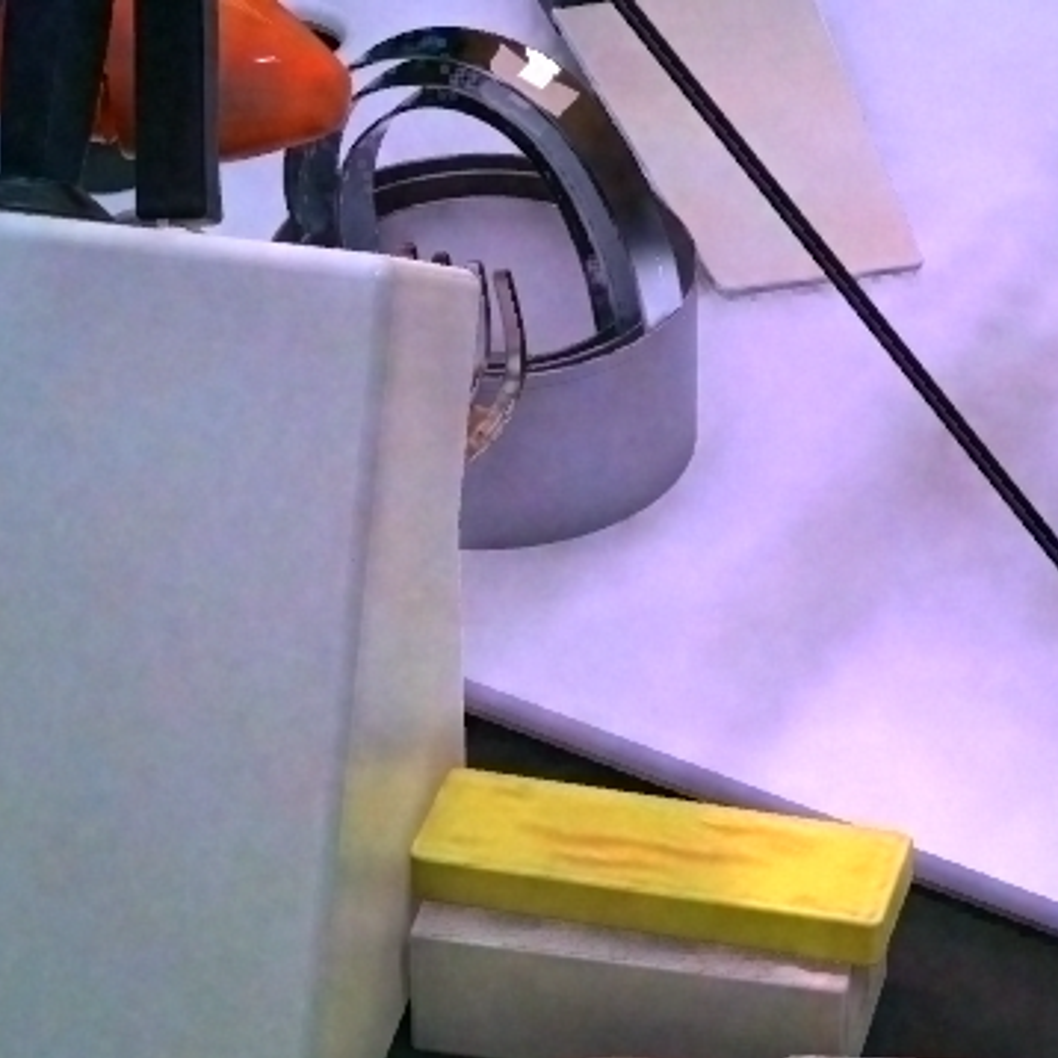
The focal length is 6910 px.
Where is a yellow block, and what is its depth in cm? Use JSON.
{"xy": [687, 876], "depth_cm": 107.0}
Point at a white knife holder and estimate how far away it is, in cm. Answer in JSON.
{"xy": [252, 648], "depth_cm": 102.5}
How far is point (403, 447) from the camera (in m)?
1.04
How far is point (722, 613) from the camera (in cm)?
118.1
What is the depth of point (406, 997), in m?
1.08
